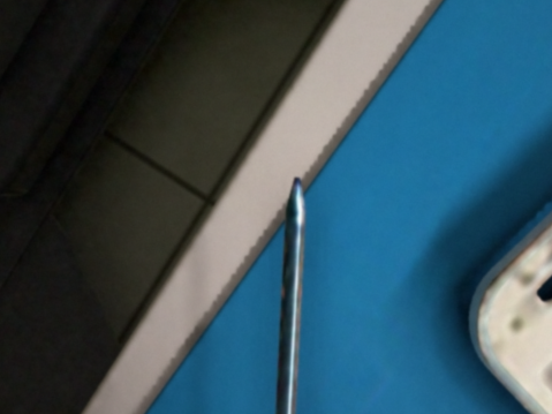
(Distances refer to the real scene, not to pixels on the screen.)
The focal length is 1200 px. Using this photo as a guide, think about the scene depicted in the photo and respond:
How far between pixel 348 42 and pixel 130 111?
2.712ft

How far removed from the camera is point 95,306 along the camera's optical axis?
2.929 ft

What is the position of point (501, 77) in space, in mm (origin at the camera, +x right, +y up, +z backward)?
(24, 14, -129)

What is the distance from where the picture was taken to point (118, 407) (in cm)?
13.1

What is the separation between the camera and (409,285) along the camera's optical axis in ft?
0.424

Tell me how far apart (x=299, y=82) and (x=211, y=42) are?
824 millimetres

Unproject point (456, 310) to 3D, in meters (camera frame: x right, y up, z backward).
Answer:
(0.020, -0.011, -0.129)

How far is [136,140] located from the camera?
3.106 ft

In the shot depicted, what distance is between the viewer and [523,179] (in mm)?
129

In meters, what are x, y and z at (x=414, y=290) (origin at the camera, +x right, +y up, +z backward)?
(0.015, -0.009, -0.129)

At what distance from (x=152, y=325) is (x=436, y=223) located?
0.107 ft

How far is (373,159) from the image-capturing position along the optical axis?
12.9 cm

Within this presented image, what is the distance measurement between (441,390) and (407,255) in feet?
0.050

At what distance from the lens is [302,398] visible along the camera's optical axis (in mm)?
129

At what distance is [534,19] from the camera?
129 millimetres

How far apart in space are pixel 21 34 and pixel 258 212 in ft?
2.248

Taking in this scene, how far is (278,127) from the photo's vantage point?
131 millimetres
